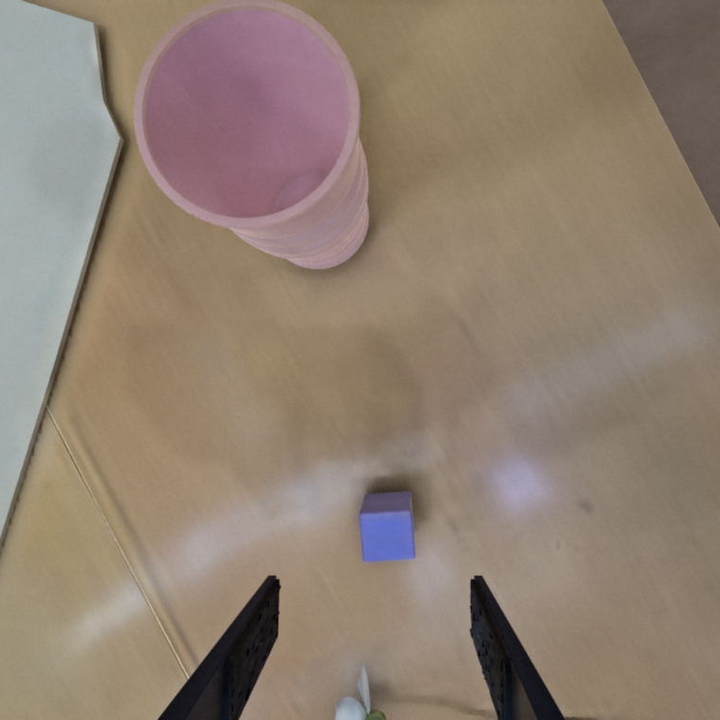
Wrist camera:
depth reading for the purple cube at (389, 533) - 8 inches
estimated width of the purple cube at (389, 533) - 1 inch
spatial distance the white flower at (351, 705) to the pink ribbed cup at (249, 133) - 13 inches
